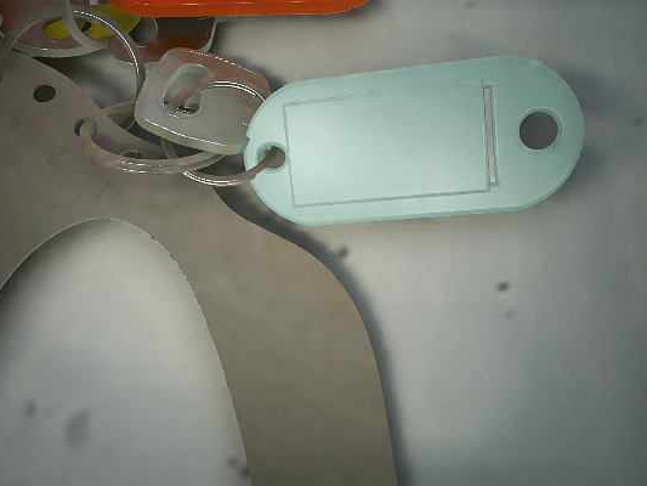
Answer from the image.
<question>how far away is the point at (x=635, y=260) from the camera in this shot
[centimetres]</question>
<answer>About 12.1 cm.</answer>
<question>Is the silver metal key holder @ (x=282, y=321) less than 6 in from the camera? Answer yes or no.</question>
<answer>Yes.</answer>
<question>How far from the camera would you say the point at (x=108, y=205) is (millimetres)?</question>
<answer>About 114 mm.</answer>
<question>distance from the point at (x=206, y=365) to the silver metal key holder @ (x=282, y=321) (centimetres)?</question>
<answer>About 1.4 cm.</answer>
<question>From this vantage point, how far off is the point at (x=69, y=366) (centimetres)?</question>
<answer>About 11.3 cm.</answer>
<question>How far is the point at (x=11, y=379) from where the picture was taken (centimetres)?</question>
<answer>About 11.2 cm.</answer>
